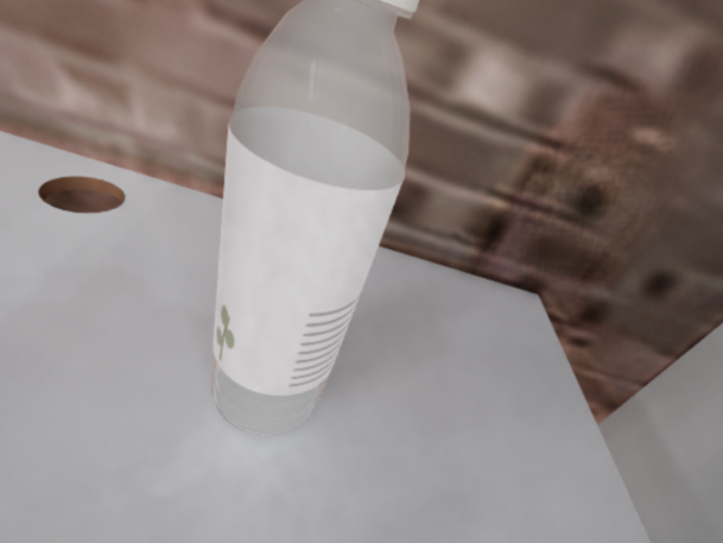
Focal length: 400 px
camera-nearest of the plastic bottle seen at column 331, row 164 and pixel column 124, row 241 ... The plastic bottle seen at column 331, row 164
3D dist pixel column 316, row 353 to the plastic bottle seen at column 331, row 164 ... 93mm
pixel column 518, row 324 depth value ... 405mm
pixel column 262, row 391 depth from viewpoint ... 197mm
